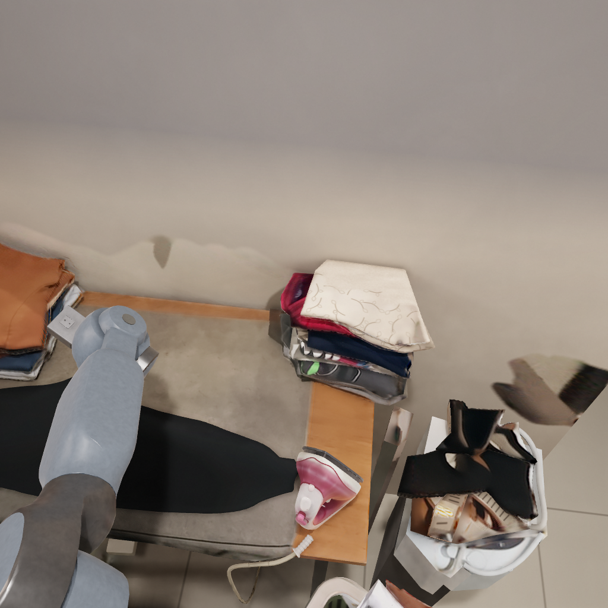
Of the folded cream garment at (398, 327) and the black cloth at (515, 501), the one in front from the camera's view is the folded cream garment.
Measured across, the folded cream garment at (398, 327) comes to 19.4 cm.
